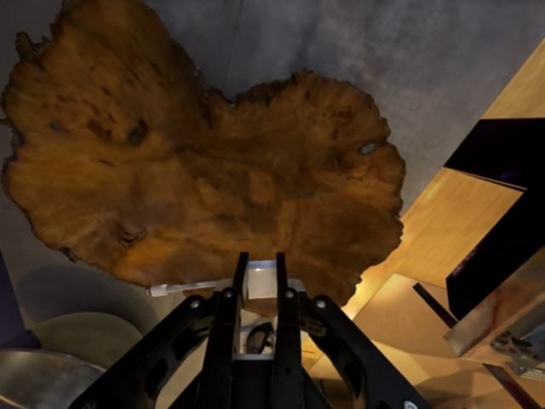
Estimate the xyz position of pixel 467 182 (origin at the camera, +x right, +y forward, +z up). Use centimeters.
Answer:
(105.4, 96.5, 11.7)

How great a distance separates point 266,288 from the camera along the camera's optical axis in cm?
15.6

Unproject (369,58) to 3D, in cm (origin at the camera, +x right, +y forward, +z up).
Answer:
(7.7, 14.3, 11.6)

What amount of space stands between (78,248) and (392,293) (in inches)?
66.50

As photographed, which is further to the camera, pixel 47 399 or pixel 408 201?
pixel 47 399

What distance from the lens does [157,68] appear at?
0.118m

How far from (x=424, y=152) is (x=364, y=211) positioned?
9.1cm

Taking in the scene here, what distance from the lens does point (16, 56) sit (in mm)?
145

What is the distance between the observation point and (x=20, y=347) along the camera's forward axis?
0.194 m

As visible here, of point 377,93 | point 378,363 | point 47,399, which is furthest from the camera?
point 47,399

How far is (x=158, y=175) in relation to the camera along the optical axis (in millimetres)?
163

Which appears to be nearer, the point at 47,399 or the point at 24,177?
the point at 24,177

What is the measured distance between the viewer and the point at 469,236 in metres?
1.107

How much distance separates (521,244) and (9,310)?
2.503ft

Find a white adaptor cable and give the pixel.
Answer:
(256, 288)

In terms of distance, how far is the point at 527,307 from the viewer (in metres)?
0.225

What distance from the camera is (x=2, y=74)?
0.493 feet

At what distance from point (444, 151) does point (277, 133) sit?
166 millimetres
